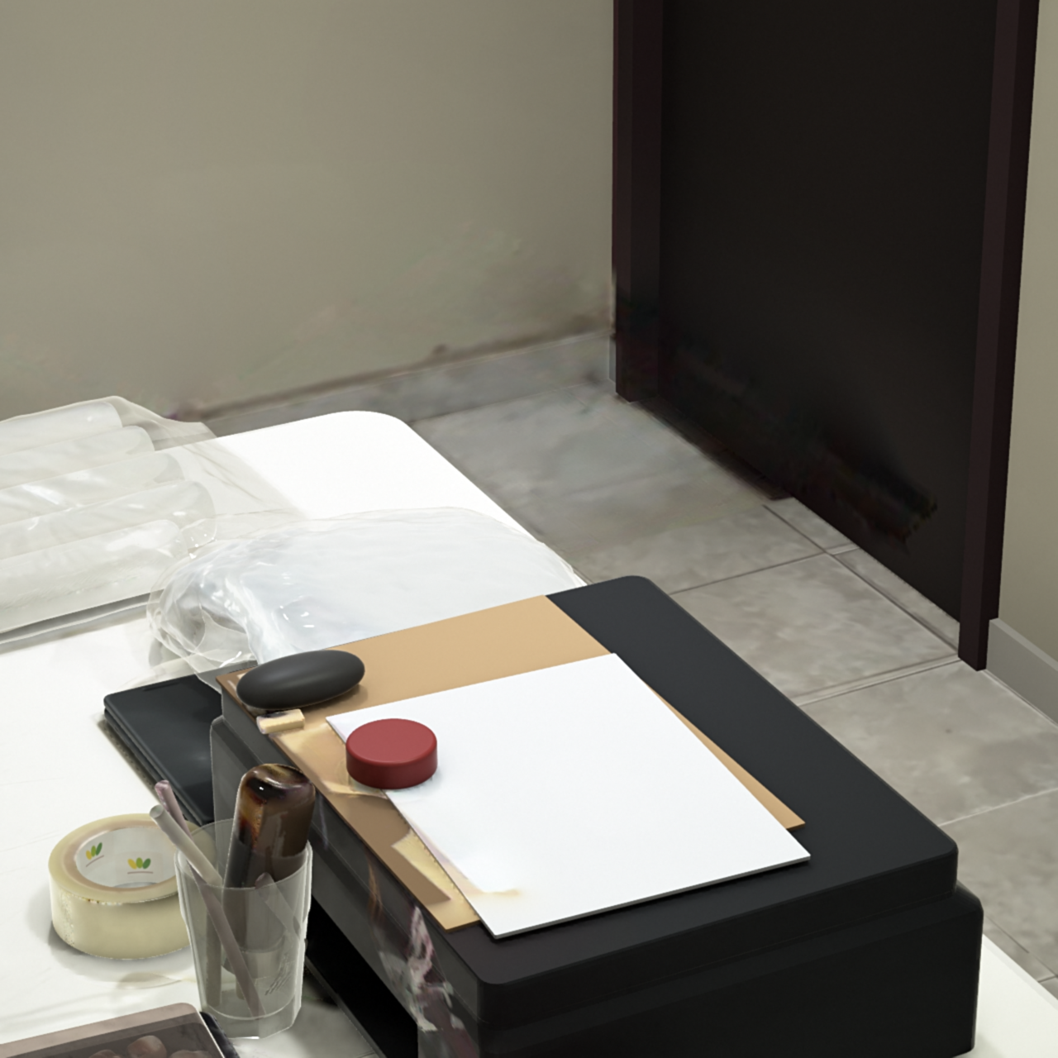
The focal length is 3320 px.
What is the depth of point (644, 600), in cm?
233.2
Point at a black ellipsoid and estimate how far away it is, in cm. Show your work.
Location: (321, 669)
Endpoints: (237, 695), (364, 663)
Apparent size = √((364 − 237)² + (695 − 663)²) = 131 px
True size ≈ 8.9 cm
Distance from the camera = focal length × true size / apparent size = 3320 × 8.9 / 131 = 225.6 cm
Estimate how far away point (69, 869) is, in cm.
222.3
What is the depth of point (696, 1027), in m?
1.988
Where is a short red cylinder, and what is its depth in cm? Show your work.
Location: (412, 751)
Endpoints: (345, 754), (437, 754)
Apparent size = 437 − 345 = 92 px
True size ≈ 5.8 cm
Distance from the camera = focal length × true size / apparent size = 3320 × 5.8 / 92 = 209.3 cm
